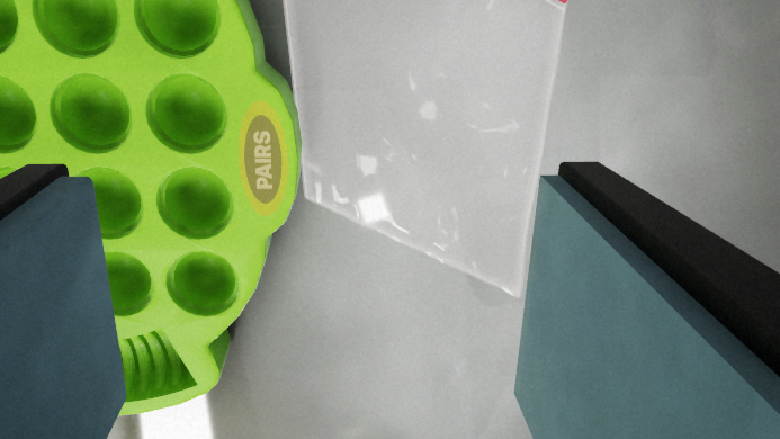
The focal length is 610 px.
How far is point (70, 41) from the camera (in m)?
0.138
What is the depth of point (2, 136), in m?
0.146
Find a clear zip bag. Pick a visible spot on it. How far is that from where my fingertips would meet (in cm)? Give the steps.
Where the fingertips would meet: pixel (317, 292), depth ≈ 7.0 cm
Clear zip bag: pixel (418, 62), depth ≈ 14.4 cm
Ahead = object depth - fingertip depth = 14.4 - 7.0 = 7.4 cm
Right of the fingertips ≈ 2.0 cm
Down from the fingertips ≈ -4.4 cm
Total distance = √(ahead² + right² + down²) = √(7.4² + 2.0² + (-4.4)²) = 8.8 cm
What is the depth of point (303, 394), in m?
0.187
